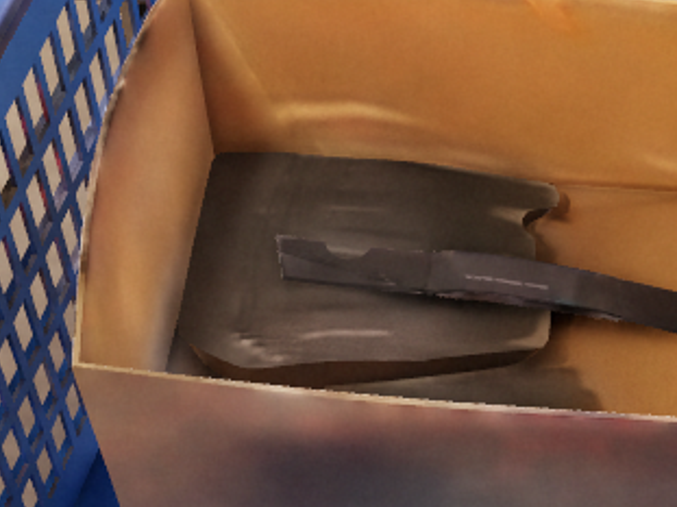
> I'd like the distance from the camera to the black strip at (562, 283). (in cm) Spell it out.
one hundred twenty-one centimetres
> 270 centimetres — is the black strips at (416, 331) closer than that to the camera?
yes
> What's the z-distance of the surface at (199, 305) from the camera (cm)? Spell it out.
one hundred twenty centimetres
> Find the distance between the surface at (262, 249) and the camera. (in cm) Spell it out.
one hundred twenty-three centimetres
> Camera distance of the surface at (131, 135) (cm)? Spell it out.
one hundred thirteen centimetres
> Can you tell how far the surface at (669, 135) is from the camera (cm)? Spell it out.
one hundred twenty-three centimetres
